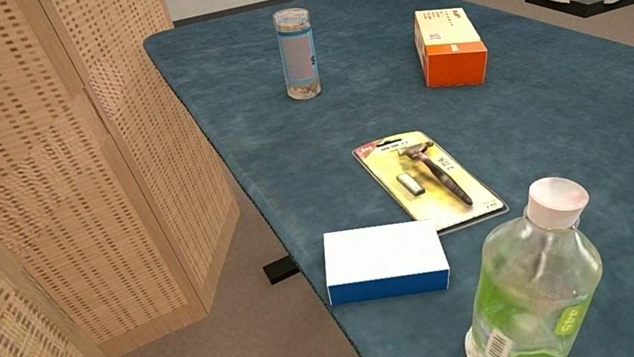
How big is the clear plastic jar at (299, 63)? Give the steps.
Actual size ≈ 10.3 cm
Opposite edges: (293, 27), (305, 99)
Size in the image = √((305 - 293)² + (99 - 27)²) = 73 px
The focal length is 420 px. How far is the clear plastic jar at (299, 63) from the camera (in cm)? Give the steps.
Distance = focal length · actual size / size in the image = 420 · 10.3 / 73 = 59.3 cm
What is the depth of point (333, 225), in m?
0.435
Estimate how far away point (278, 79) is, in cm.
73.5
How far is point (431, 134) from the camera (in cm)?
55.8
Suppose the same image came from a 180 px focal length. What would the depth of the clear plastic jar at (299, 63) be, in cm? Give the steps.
Distance = focal length · actual size / size in the image = 180 · 10.3 / 73 = 25.4 cm
